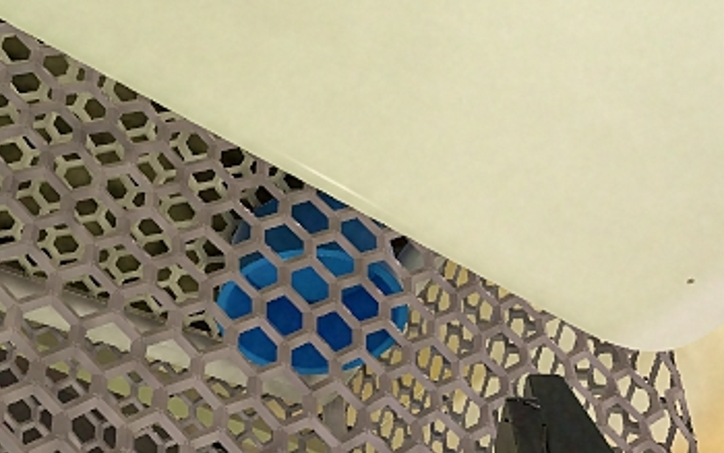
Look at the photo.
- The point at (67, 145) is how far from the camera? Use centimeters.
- The camera is 50.1 cm from the point at (67, 145).
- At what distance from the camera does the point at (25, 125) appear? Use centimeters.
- Approximately 49.7 cm.
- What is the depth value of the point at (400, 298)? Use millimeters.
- Depth: 537 mm.
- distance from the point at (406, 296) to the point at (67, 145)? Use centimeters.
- 14.5 cm
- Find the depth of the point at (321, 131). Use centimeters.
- Approximately 25.7 cm.
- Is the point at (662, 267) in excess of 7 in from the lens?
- yes
